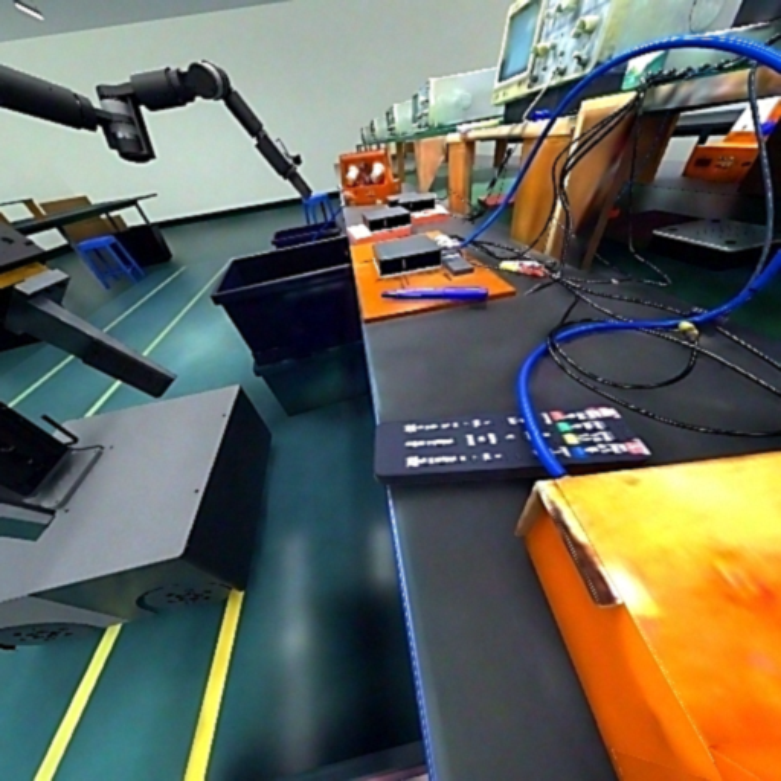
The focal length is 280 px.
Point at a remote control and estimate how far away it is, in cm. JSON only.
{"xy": [467, 449], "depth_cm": 18.9}
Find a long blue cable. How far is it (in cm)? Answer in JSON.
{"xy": [754, 51], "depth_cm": 20.1}
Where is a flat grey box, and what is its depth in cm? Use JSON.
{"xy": [707, 247], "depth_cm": 36.4}
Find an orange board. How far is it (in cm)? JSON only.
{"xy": [472, 275], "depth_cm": 43.1}
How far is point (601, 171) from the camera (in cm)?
35.1
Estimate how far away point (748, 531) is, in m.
0.093
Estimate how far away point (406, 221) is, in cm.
66.9
